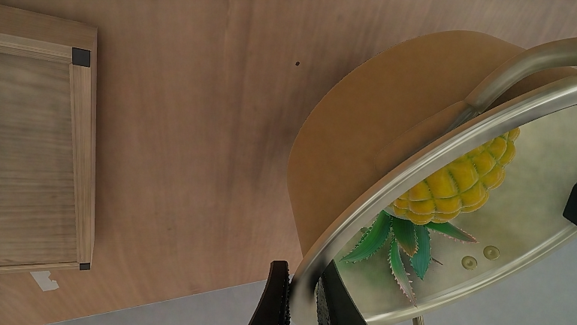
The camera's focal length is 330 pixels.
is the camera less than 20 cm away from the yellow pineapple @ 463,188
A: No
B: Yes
B

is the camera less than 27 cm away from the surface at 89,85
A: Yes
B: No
A

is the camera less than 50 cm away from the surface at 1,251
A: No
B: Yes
B

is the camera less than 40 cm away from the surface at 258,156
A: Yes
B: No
A

